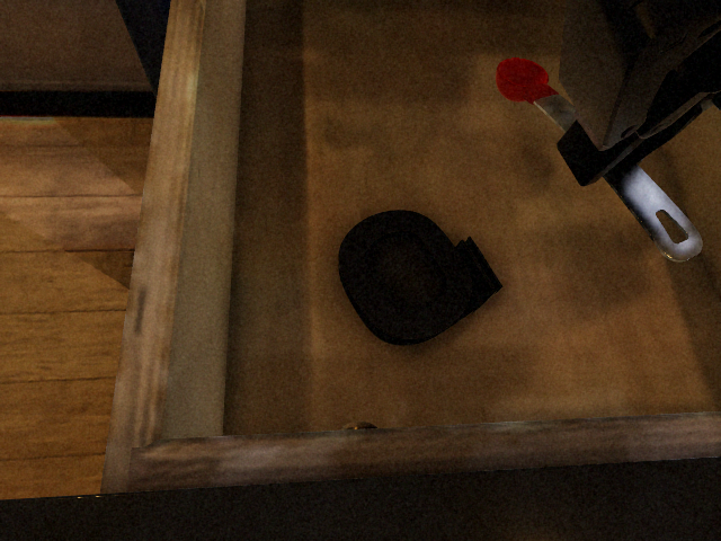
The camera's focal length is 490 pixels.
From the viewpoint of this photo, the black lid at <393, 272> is 226 millimetres away.
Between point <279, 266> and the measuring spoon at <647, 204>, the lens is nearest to the measuring spoon at <647, 204>.
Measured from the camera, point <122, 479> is 116 millimetres away.
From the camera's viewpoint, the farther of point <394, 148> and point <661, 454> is point <394, 148>.
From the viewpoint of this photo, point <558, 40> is 316 millimetres away.
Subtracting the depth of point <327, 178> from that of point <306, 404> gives -48 millimetres.
